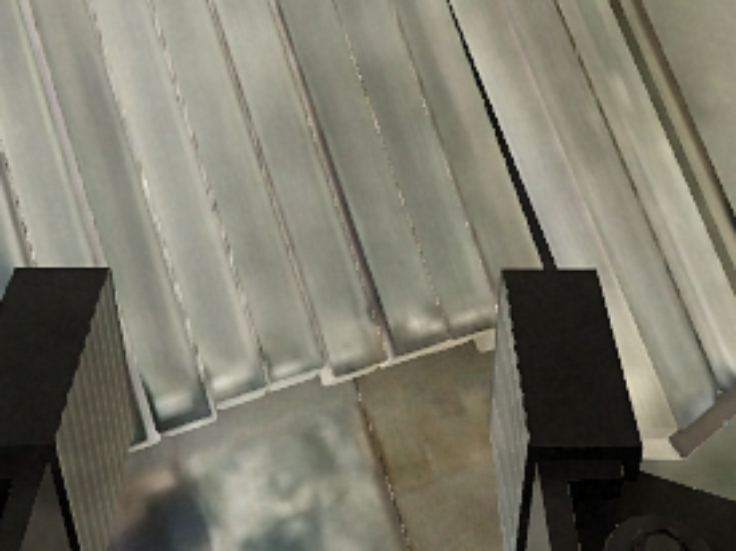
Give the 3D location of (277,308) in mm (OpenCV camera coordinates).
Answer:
(-15, 5, 189)

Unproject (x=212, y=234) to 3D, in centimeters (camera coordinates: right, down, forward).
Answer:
(-2.6, -0.7, 18.9)

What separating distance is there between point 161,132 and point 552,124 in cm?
6.9

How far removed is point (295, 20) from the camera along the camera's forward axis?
0.196 metres

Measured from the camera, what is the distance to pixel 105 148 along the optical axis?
0.189m

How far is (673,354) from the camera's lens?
0.195 m

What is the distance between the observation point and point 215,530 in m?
0.211

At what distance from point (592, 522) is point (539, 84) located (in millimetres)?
135

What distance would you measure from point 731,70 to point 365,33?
0.287 ft

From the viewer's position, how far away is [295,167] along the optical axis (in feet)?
0.632

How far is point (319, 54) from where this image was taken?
0.643 feet

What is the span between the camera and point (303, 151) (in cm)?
19.3

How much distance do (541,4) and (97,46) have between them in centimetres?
8.0

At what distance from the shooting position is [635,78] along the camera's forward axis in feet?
0.662

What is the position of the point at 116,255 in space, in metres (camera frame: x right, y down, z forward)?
(-0.042, -0.003, 0.187)

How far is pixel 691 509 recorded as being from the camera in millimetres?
76
